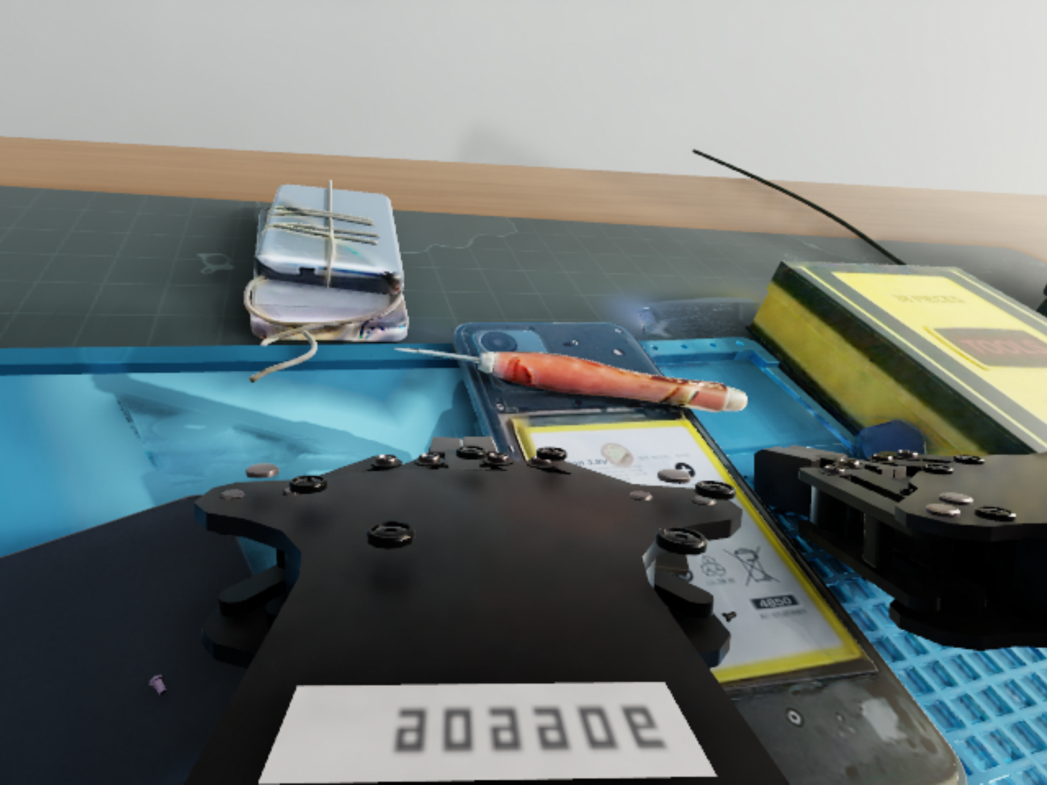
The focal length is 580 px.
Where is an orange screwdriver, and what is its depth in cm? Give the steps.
Pixel: (555, 372)
Opposite edges: (394, 349), (747, 400)
Size in pixels = √((747 - 394)² + (400 - 349)²) = 357 px
True size ≈ 12.2 cm
Depth = focal length · true size / size in pixels = 580 · 12.2 / 357 = 19.8 cm
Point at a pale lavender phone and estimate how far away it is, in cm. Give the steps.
Pixel: (337, 322)
Opposite edges: (252, 326), (407, 316)
Size in pixels = √((407 - 252)² + (326 - 316)²) = 155 px
True size ≈ 5.9 cm
Depth = focal length · true size / size in pixels = 580 · 5.9 / 155 = 22.1 cm
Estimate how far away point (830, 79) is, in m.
0.600
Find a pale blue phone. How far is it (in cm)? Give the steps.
Pixel: (339, 239)
Opposite edges: (265, 224), (397, 243)
Size in pixels = √((397 - 265)² + (243 - 224)²) = 133 px
True size ≈ 5.9 cm
Depth = focal length · true size / size in pixels = 580 · 5.9 / 133 = 25.7 cm
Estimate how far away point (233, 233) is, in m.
0.291
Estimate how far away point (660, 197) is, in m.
0.444
